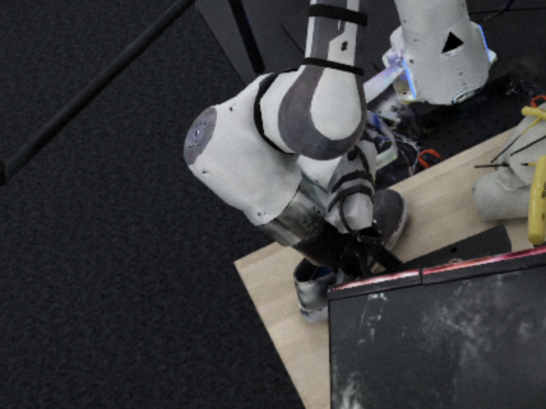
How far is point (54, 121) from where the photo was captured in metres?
1.582

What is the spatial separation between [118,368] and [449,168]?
1.354 metres

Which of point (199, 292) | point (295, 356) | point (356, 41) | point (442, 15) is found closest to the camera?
point (356, 41)

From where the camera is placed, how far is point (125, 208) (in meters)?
3.128

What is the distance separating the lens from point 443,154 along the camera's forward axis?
177.1 centimetres

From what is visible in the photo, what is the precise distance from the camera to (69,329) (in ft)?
9.286

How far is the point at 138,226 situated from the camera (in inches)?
120.25

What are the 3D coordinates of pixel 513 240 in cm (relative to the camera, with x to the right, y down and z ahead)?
(33.0, 4.9, 145.6)

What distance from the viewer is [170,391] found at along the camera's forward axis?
2578 millimetres

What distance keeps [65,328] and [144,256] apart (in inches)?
11.61

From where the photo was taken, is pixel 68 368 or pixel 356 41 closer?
pixel 356 41

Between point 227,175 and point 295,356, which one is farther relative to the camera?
point 295,356

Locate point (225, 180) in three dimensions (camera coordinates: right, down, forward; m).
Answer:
(-0.055, -0.028, 1.209)

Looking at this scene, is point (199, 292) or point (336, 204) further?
point (199, 292)

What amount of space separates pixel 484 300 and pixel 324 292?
0.417 meters

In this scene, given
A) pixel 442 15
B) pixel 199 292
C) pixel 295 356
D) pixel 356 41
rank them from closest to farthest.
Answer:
1. pixel 356 41
2. pixel 295 356
3. pixel 442 15
4. pixel 199 292

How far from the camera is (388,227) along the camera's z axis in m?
1.493

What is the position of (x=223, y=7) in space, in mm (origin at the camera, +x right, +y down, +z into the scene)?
(-108, -435, 2328)

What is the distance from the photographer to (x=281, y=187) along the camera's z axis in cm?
123.1

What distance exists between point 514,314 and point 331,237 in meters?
0.317

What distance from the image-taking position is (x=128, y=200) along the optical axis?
124.05 inches

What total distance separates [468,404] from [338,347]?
14.7cm

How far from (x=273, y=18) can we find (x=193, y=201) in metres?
0.940
